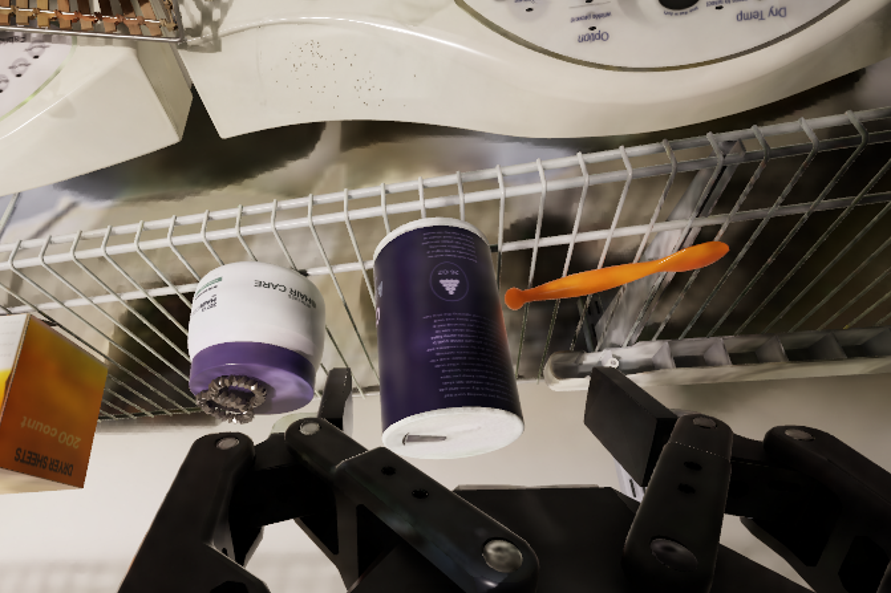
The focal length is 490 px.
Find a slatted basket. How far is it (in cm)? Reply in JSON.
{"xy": [19, 9], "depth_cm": 39.7}
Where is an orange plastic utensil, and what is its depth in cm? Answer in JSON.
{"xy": [607, 277], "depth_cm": 36.5}
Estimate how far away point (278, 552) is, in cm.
55.3
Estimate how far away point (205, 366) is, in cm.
32.3
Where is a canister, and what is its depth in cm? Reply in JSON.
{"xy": [454, 350], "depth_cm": 27.2}
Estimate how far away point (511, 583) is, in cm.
6.8
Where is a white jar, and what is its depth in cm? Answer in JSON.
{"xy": [288, 305], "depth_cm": 34.2}
